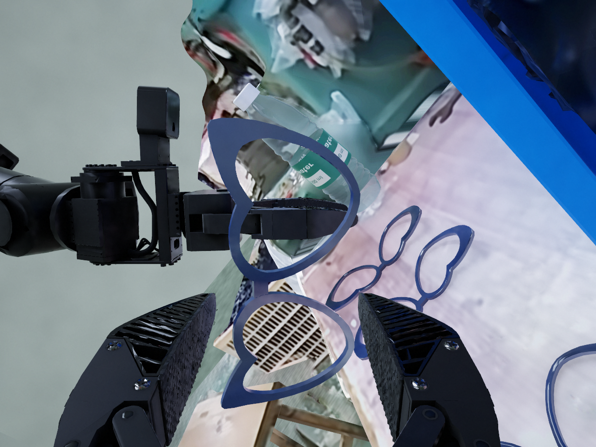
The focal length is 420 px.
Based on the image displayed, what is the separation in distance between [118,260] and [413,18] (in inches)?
14.03

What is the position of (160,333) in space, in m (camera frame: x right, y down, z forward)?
(-0.049, 0.039, 0.149)

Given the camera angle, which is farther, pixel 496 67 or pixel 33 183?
pixel 33 183

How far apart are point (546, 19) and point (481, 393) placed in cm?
12.1

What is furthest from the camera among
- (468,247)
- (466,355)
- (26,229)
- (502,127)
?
(26,229)

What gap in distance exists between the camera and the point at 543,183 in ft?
0.650

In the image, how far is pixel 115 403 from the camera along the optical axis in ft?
0.383

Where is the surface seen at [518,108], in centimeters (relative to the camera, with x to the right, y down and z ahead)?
(9.5, -4.9, 17.9)

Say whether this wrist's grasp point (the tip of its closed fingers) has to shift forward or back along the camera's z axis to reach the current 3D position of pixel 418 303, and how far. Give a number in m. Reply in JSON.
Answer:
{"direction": "forward", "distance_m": 0.149}

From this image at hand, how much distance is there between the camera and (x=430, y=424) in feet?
0.360

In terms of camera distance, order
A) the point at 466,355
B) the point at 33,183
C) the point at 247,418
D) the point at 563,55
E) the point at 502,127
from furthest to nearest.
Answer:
1. the point at 247,418
2. the point at 33,183
3. the point at 502,127
4. the point at 563,55
5. the point at 466,355

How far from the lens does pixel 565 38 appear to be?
15.1cm

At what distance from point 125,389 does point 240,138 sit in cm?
10.0

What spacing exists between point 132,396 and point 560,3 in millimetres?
178

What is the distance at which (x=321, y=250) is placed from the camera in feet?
0.584

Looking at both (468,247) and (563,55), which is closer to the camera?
(563,55)

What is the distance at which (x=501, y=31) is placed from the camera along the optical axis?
340 mm

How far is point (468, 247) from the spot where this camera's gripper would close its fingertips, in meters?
0.190

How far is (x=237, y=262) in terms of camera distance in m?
0.167

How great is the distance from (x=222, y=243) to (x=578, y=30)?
1.020ft

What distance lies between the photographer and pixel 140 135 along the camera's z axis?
39.9 centimetres

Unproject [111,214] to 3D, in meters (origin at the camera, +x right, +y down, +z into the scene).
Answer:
(-0.183, -0.008, 0.410)

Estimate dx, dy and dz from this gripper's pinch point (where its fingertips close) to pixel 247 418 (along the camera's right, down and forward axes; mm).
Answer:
(-111, 415, 758)

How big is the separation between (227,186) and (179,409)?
8.3 centimetres

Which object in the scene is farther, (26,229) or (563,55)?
(26,229)

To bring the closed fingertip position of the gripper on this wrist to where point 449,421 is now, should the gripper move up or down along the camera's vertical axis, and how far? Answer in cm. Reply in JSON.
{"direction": "down", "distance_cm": 1.9}

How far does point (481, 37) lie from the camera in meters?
0.167
